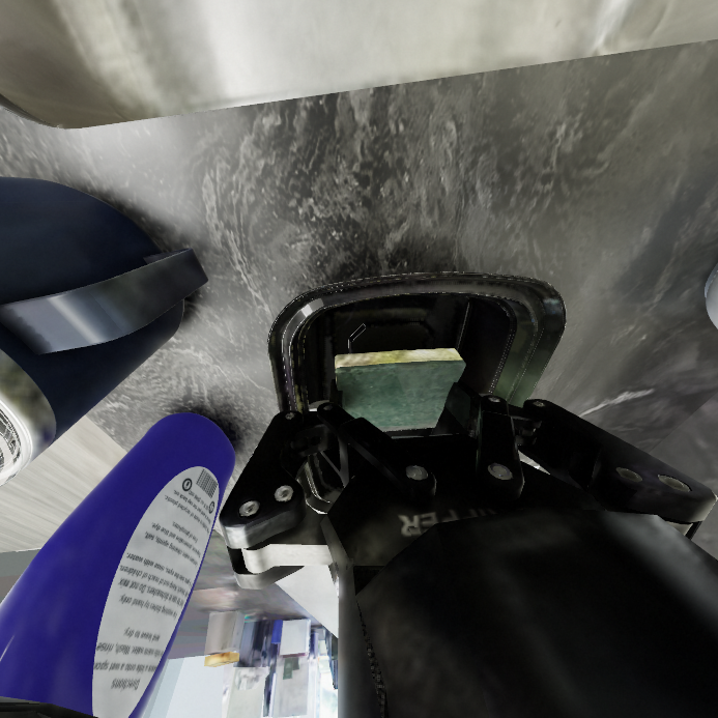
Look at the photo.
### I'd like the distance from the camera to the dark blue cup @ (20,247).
About 6.5 centimetres

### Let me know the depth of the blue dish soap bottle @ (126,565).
About 11.3 centimetres

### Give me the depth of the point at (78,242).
About 8.0 centimetres

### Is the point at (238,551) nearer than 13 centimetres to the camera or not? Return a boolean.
True

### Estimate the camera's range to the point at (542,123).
About 11.9 centimetres

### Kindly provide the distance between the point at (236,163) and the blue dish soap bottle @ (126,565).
About 21.5 centimetres

